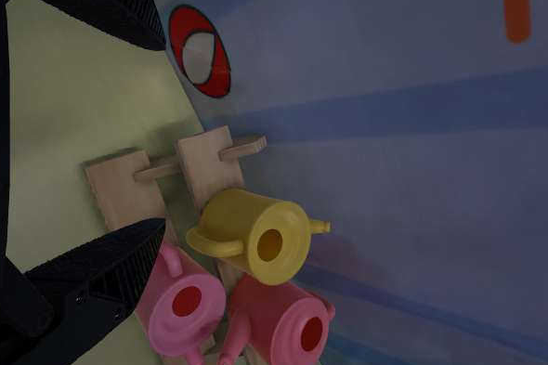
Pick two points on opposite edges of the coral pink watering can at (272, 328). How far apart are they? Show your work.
True size: about 12.9 cm
Edges: (229, 321), (326, 338)
Size in the image = sqrt((326 - 229)^2 + (338 - 321)^2) = 98 px
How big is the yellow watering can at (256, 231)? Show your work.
True size: about 14.7 cm
Edges: (206, 207), (306, 256)
Size in the image = sqrt((306 - 206)^2 + (256 - 207)^2) = 111 px
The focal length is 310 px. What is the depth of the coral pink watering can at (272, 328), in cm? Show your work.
Depth = focal length * true size / size in the image = 310 * 12.9 / 98 = 40.8 cm
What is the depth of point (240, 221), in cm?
36.2
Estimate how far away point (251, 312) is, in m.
0.403
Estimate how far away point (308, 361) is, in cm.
39.3
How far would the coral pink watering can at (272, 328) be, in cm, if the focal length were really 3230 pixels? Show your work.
Depth = focal length * true size / size in the image = 3230 * 12.9 / 98 = 425.2 cm
